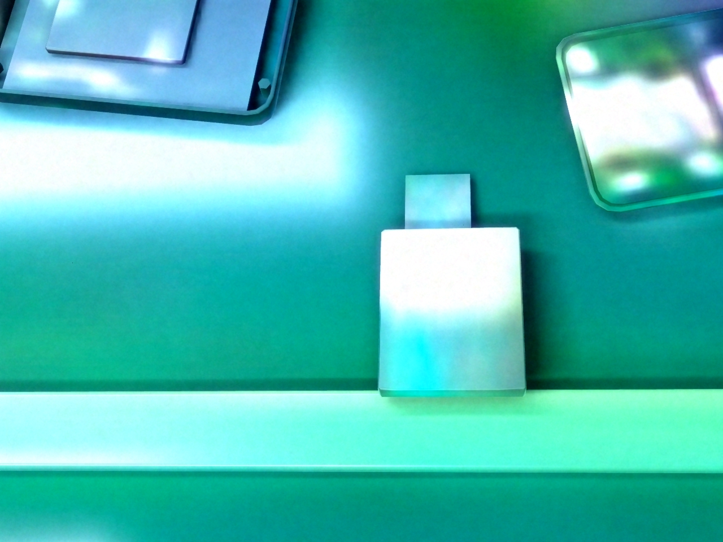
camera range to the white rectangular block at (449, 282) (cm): 50.5
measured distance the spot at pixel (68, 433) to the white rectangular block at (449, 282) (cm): 20.1
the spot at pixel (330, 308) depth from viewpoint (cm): 52.7
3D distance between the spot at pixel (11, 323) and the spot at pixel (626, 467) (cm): 32.0
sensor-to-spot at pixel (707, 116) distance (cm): 54.0
